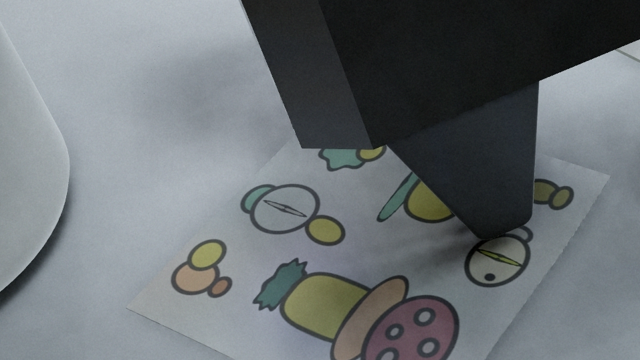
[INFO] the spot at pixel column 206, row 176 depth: 23.9 cm
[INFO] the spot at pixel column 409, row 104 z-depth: 9.1 cm
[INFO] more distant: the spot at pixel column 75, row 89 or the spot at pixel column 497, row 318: The spot at pixel column 75, row 89
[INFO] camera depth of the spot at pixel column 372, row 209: 21.9 cm
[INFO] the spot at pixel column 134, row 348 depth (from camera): 20.6 cm
